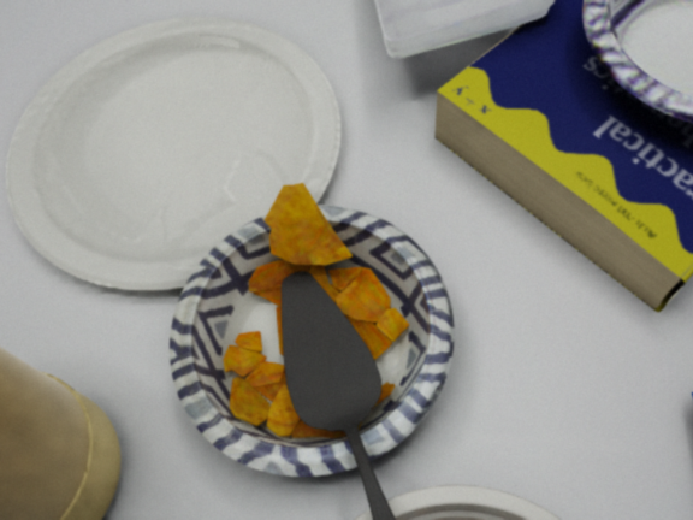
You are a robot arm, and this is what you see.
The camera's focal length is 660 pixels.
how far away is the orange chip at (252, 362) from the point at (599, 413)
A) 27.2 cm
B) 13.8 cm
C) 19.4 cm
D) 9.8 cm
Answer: C) 19.4 cm
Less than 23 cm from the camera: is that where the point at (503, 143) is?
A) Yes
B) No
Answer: B) No
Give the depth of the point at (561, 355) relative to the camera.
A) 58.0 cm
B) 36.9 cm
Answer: B) 36.9 cm
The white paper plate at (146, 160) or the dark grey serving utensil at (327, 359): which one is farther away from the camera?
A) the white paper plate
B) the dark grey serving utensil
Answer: A) the white paper plate
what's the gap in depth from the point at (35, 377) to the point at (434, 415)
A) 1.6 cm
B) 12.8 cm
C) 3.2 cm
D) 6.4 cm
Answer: D) 6.4 cm
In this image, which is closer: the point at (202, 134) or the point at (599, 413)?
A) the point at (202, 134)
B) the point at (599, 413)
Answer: B) the point at (599, 413)
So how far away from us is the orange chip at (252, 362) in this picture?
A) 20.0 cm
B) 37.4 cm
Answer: B) 37.4 cm
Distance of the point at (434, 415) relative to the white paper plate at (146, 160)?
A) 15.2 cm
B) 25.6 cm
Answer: B) 25.6 cm
